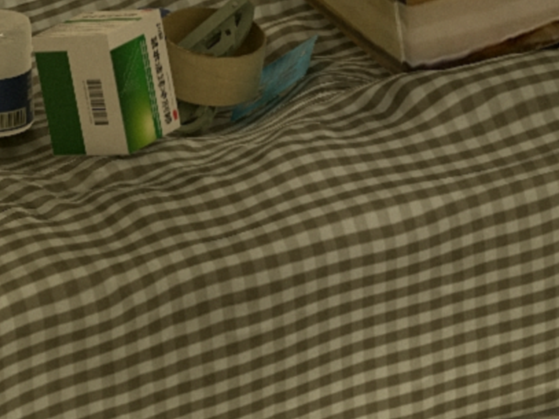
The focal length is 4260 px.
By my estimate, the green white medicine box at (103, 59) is 3.03 m from the camera.
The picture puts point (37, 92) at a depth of 3.22 m.
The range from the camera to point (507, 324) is 3.03 m.
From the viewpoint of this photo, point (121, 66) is 3.03 m away.
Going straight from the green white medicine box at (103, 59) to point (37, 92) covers 0.20 m.
